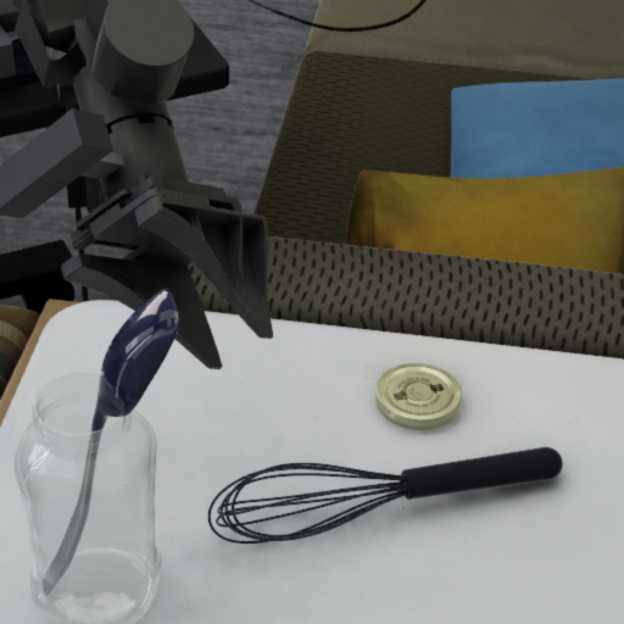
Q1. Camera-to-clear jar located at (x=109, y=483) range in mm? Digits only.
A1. 947

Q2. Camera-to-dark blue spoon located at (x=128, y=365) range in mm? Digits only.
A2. 925

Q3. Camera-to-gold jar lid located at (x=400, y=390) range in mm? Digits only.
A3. 1210

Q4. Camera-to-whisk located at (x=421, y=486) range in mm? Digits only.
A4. 1108

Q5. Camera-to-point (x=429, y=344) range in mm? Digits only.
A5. 1269

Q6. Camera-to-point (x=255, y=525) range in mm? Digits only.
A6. 1112

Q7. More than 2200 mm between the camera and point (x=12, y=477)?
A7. no

